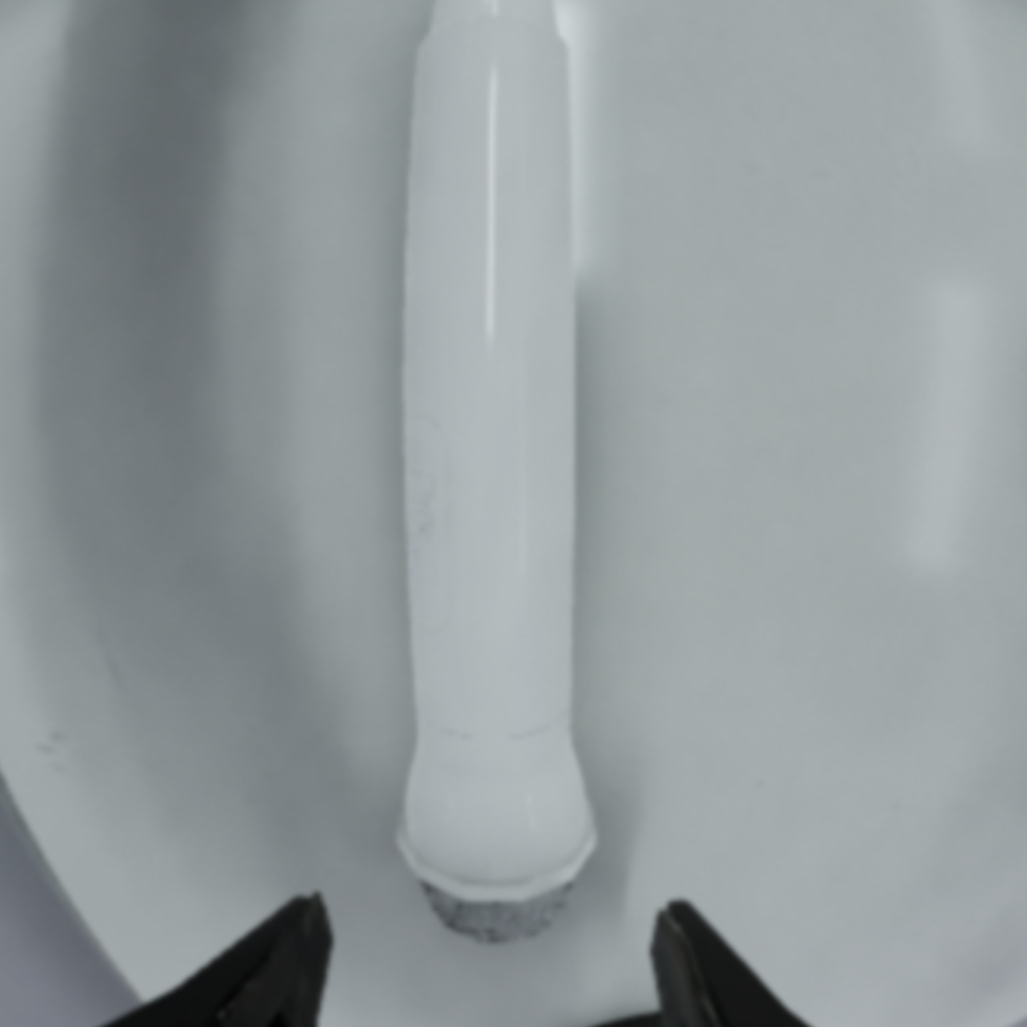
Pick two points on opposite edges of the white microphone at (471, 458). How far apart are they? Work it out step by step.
Real size ≈ 3.1 cm
Opposite edges: (405, 458), (574, 458)
Apparent size = 574 - 405 = 169 px
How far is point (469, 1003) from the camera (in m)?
0.217
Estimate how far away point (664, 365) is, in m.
0.129
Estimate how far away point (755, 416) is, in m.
0.133
